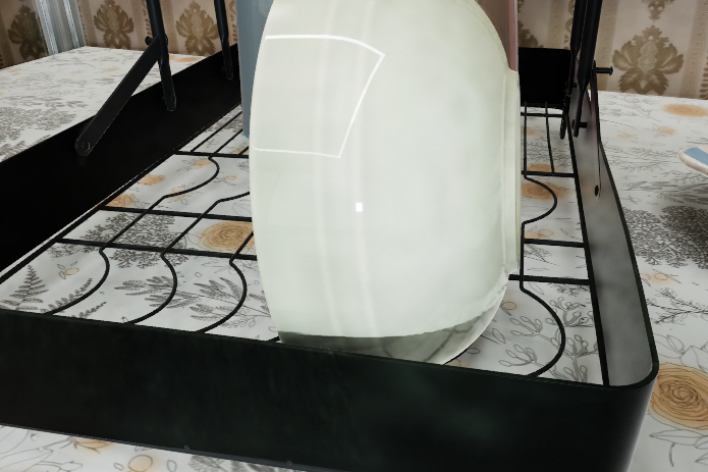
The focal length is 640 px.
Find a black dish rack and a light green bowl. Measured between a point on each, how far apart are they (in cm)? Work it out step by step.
Black dish rack: at (323, 416), depth ~ 19.3 cm
Light green bowl: at (420, 64), depth ~ 17.7 cm
Difference in the image plane ~ 10.5 cm
Depth difference = 19.3 - 17.7 = 1.6 cm
Straight-line distance = sqrt(difference in the image plane**2 + depth difference**2) = sqrt(10.5**2 + 1.6**2) = 10.6 cm
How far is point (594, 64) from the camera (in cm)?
37.3
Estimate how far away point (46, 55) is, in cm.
92.1
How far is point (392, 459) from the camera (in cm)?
19.6
